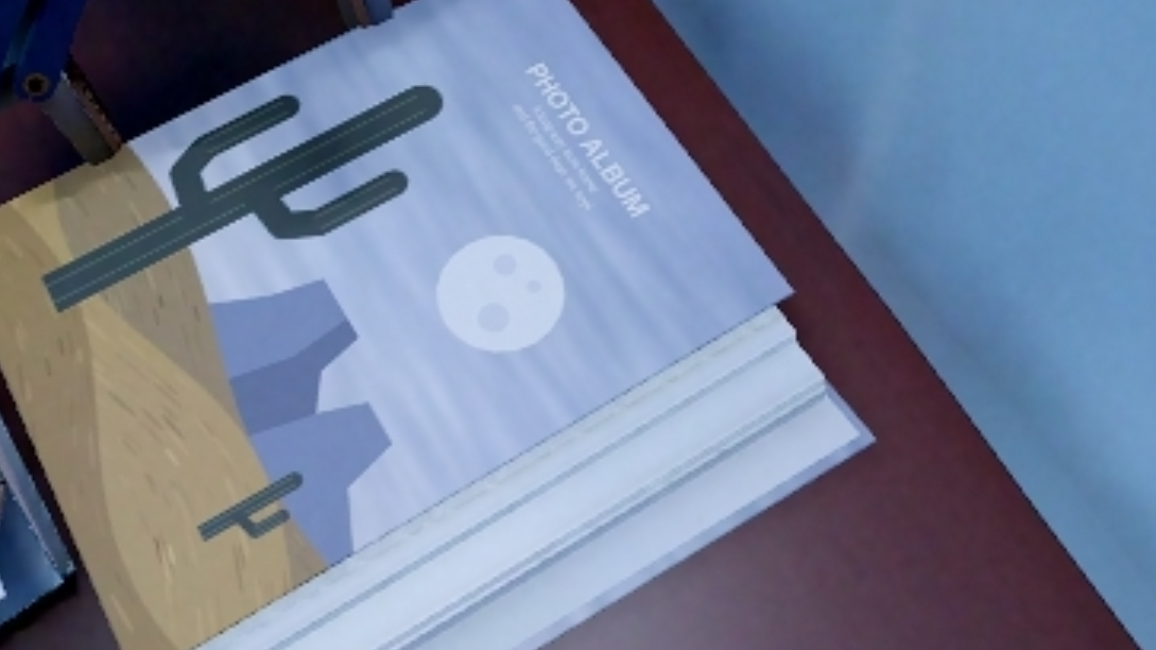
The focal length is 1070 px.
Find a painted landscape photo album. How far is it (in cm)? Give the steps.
Position in the image: (339, 317)
Edges: (76, 542), (733, 213)
Span in pixels = √((733 − 76)² + (542 − 213)²) = 735 px
Actual span ≈ 17.6 cm
Distance from the camera = focal length × actual span / span in pixels = 1070 × 17.6 / 735 = 25.6 cm
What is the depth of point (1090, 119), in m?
0.18
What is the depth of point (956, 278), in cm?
24.0
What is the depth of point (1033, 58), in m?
0.18
